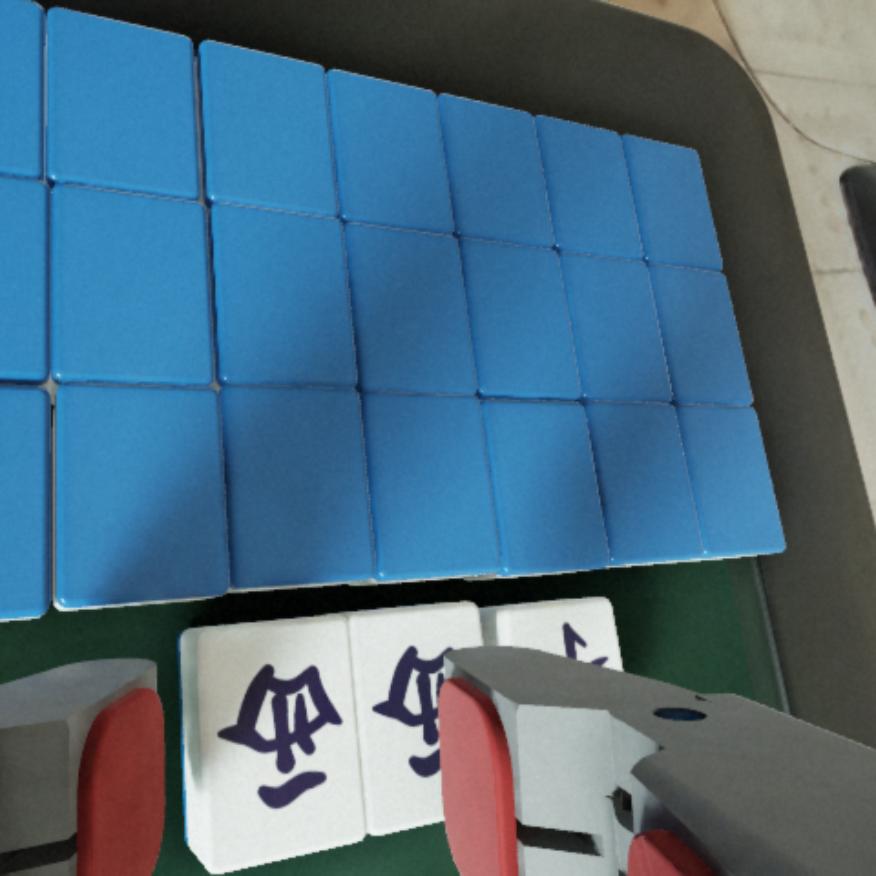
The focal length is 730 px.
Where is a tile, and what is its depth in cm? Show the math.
Position in the image: (130, 95)
Opposite edges: (46, 103), (197, 105)
Apparent size = √((197 − 46)² + (105 − 103)²) = 151 px
Real size ≈ 3.4 cm
Distance = focal length × real size / apparent size = 730 × 3.4 / 151 = 16.4 cm
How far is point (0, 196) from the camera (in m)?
0.153
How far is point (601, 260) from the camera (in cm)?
21.7
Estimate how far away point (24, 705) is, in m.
0.108
